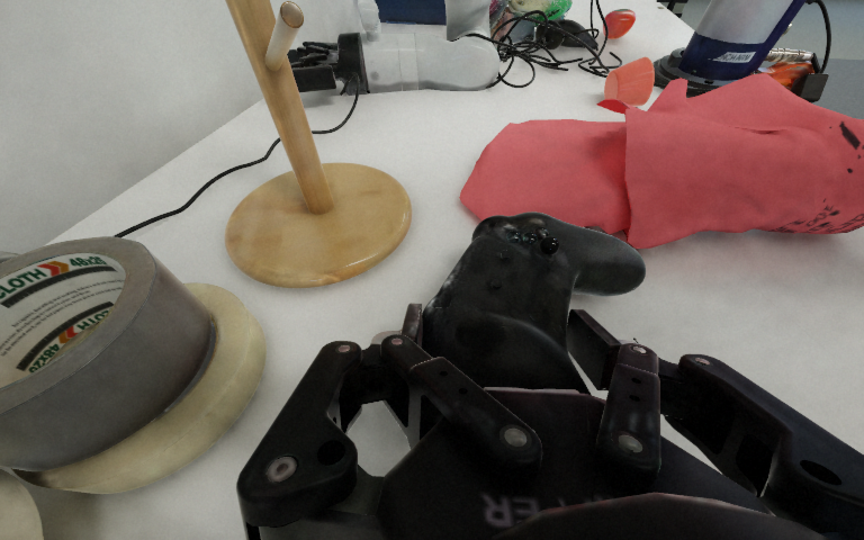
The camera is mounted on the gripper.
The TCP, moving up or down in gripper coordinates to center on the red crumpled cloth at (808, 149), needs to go 9.4 centimeters up.
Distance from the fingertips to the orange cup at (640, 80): 42.6 centimeters.
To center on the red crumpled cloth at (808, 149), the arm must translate right.
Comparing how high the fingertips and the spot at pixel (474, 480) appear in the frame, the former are higher.
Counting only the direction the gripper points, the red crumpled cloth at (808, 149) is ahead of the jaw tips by 9.7 centimeters.
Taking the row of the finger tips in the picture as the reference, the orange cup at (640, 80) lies above it.
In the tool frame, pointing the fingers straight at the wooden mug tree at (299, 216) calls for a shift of 15.0 centimeters to the left and 4.0 centimeters up.
